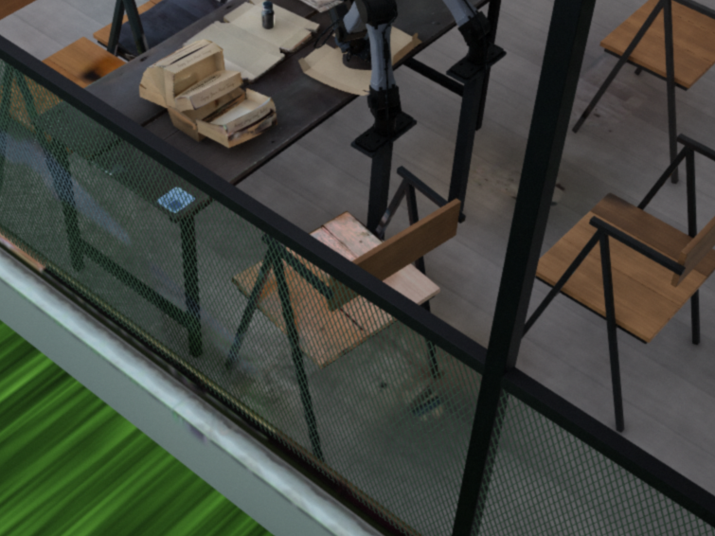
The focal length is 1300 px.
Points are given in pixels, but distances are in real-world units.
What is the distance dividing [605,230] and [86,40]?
1.989 metres

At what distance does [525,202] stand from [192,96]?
1.518m

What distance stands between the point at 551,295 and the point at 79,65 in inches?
70.18

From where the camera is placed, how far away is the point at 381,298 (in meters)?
2.891

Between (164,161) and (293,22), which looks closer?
(164,161)

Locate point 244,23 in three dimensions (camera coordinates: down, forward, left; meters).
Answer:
(-0.783, 4.142, 0.361)

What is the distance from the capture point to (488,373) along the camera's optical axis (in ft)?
9.117

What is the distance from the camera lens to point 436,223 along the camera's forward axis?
345.2 centimetres

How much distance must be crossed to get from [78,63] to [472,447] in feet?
7.029

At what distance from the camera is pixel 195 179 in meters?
3.135

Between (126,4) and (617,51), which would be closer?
(126,4)

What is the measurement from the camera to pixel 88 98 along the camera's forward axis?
3303mm

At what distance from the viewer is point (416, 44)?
161.98 inches

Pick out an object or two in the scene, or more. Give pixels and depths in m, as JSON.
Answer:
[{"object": "cardboard box", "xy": [217, 96], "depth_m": 3.714}, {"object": "wooden chair", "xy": [421, 241], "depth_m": 3.454}]

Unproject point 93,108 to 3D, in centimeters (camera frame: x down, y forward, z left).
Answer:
(-40.5, 327.9, 67.0)

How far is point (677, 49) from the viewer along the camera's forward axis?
15.038 ft

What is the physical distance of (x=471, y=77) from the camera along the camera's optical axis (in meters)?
4.004

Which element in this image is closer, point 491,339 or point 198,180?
point 491,339
